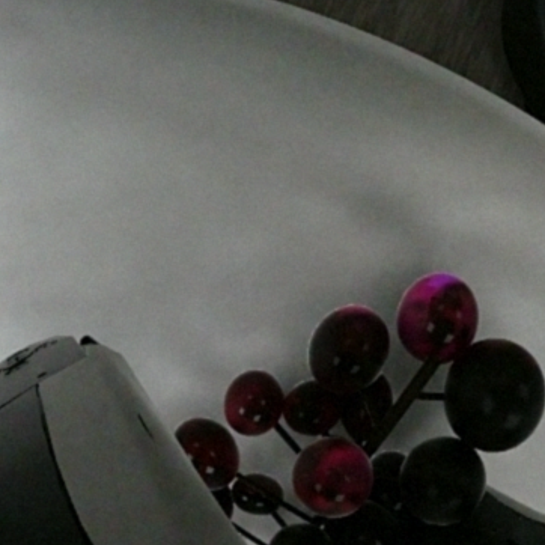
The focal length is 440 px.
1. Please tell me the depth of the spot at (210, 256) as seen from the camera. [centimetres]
I'd estimate 12.5cm.
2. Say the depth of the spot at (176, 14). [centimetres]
The depth is 12.6cm.
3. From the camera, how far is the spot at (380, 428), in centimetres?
Approximately 8.1cm.
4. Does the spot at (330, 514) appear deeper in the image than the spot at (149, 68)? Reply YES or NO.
NO.
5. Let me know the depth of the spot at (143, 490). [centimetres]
The depth is 1.8cm.
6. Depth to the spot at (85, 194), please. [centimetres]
Maybe 12.5cm.
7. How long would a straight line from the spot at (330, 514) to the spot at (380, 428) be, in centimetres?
approx 2.0cm
